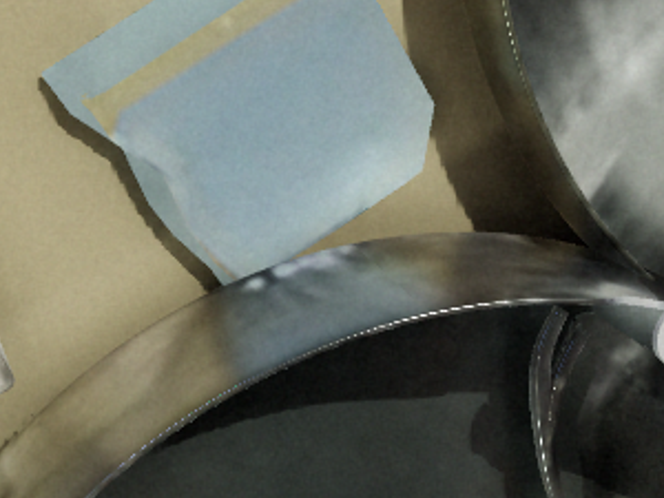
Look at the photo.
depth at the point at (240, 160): 17.9 centimeters.
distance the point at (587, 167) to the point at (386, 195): 2.4 centimeters.
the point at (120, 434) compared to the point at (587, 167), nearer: The point at (120, 434).
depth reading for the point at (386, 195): 18.6 centimeters.
